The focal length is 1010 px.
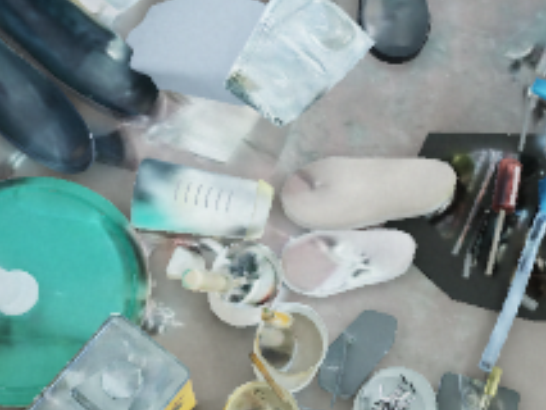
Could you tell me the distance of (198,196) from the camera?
3.654ft

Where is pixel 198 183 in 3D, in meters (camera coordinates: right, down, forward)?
(-0.078, -0.024, 1.119)

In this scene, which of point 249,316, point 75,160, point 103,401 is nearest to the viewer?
point 103,401

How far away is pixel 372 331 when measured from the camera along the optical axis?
45.04 inches

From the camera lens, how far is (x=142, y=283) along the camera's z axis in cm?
113.5

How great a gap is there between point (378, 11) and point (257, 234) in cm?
32.0

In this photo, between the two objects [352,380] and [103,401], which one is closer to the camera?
[103,401]

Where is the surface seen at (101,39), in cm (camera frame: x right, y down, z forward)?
(-19.5, -19.1, 121.3)

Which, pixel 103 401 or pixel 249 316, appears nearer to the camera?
pixel 103 401

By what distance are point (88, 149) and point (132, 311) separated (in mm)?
194

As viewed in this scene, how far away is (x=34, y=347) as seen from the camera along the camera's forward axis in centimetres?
111.4

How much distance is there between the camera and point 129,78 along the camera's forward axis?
47.43 inches

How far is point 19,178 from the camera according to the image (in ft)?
3.832

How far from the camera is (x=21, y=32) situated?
120.3 centimetres

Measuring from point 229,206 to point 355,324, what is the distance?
7.66 inches

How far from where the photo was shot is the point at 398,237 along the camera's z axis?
1.140 metres

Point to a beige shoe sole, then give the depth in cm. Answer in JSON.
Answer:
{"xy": [385, 190], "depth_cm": 115.0}

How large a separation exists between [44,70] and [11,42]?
54mm
